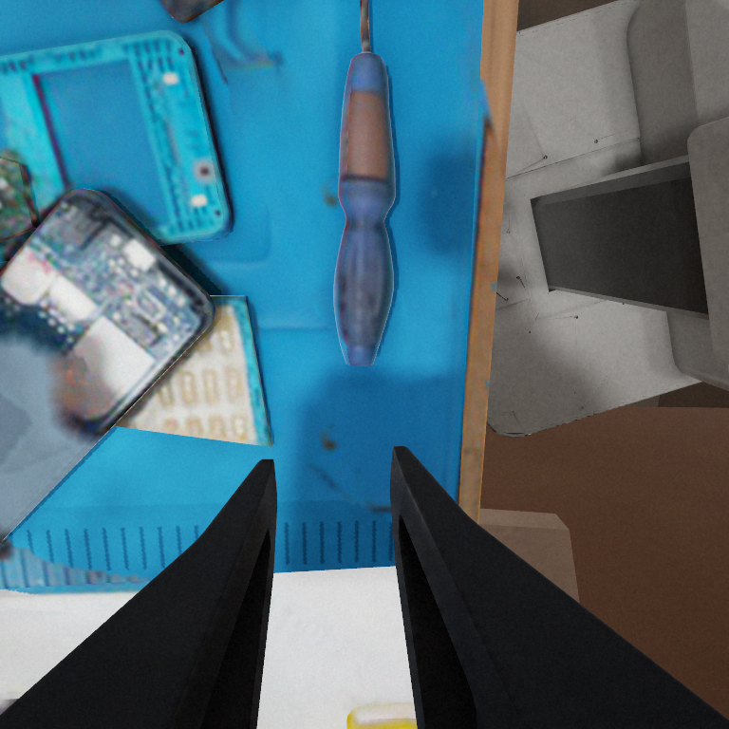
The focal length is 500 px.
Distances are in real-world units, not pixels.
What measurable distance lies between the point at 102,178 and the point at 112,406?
0.06 metres

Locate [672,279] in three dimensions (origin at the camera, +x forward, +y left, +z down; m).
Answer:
(0.411, -0.252, -0.069)

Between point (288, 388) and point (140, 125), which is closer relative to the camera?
point (140, 125)

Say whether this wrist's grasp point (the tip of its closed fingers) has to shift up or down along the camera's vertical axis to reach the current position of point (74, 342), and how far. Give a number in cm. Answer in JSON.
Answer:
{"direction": "up", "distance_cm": 3.1}

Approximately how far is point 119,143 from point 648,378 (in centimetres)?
73.6

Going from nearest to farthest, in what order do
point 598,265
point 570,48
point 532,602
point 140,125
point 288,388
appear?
point 532,602
point 140,125
point 288,388
point 598,265
point 570,48

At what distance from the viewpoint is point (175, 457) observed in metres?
0.16

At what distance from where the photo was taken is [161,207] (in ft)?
0.46

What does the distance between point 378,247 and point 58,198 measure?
8.9 centimetres

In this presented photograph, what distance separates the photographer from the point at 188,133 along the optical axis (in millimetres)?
136

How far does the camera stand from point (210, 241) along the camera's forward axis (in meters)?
0.15

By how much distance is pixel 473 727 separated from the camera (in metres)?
0.09

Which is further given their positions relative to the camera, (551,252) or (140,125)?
(551,252)

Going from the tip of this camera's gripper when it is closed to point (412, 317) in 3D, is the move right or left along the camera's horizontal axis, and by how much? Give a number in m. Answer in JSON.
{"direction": "right", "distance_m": 0.022}

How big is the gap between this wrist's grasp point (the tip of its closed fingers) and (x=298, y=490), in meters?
0.06

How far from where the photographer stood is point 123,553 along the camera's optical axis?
16.9 centimetres

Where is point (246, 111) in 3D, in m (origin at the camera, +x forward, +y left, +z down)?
(0.141, 0.033, -0.071)

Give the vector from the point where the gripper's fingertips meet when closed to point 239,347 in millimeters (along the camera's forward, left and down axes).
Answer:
(37, 31, -30)

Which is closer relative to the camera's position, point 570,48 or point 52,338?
point 52,338

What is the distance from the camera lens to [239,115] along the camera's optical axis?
14.1 cm

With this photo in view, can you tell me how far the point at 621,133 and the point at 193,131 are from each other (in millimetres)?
648

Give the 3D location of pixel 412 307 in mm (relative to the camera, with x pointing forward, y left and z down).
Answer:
(156, -15, -18)

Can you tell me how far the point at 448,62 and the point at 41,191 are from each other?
0.12 m

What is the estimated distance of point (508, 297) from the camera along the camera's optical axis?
662 millimetres

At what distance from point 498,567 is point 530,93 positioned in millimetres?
669

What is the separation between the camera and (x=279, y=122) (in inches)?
5.59

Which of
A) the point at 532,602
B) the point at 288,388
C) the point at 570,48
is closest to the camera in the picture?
the point at 532,602
